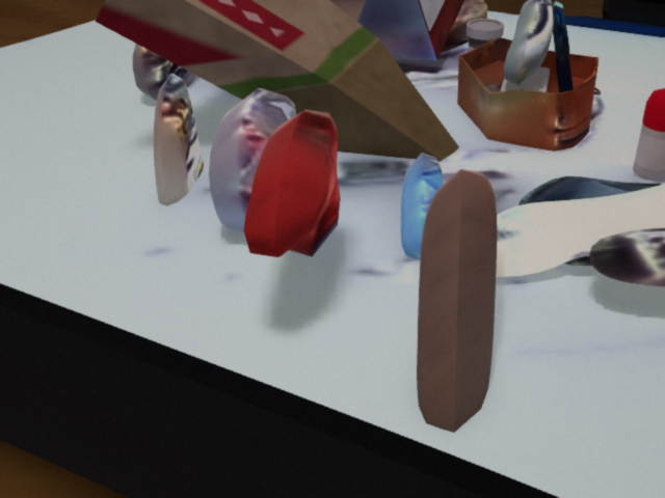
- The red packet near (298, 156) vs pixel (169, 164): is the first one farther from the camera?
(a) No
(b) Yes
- (a) No
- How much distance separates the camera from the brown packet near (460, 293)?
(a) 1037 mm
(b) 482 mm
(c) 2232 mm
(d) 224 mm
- (b) 482 mm
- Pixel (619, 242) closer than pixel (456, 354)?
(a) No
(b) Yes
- (a) No
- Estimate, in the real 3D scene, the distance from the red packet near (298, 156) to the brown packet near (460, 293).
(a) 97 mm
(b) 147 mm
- (b) 147 mm
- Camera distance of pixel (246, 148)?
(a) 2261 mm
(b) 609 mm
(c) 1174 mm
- (b) 609 mm
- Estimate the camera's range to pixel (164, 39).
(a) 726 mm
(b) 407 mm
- (a) 726 mm
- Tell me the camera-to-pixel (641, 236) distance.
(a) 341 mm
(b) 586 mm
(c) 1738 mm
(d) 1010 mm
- (b) 586 mm
